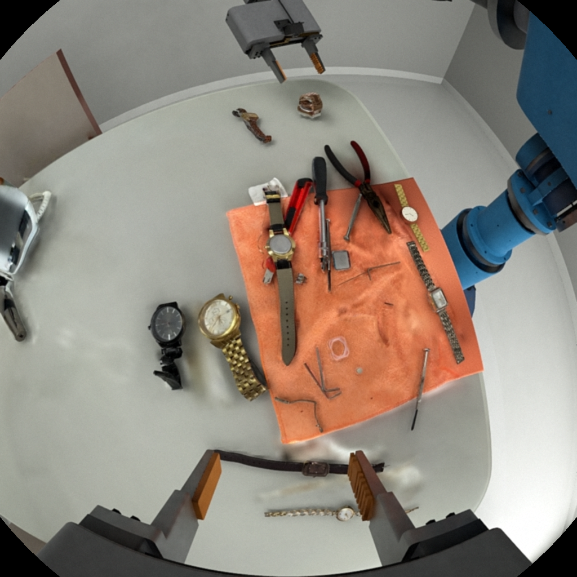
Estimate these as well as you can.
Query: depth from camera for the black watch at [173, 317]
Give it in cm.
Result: About 26.0cm
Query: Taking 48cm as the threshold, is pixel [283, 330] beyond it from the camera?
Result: Nope
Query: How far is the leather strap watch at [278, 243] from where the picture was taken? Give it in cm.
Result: About 27.6cm
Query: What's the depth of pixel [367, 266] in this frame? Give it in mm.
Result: About 292mm
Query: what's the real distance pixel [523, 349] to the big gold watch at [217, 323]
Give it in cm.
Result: About 162.3cm
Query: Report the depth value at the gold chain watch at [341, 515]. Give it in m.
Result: About 0.207m
